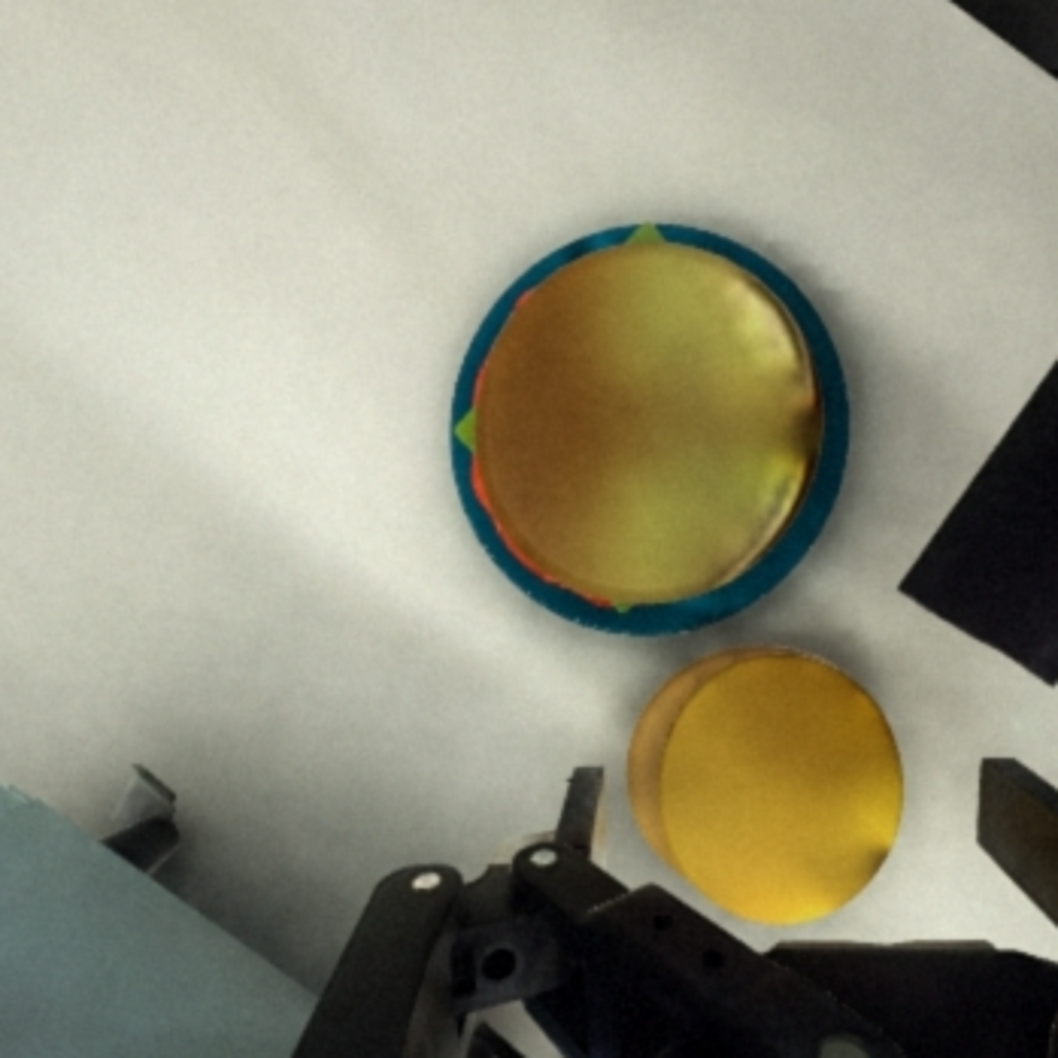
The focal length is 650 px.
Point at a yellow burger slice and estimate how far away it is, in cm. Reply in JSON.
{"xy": [789, 765], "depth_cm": 15.7}
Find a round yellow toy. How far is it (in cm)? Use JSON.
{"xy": [650, 735], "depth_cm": 16.3}
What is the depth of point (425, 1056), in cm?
8.0
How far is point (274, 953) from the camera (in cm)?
20.8
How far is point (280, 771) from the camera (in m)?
0.196
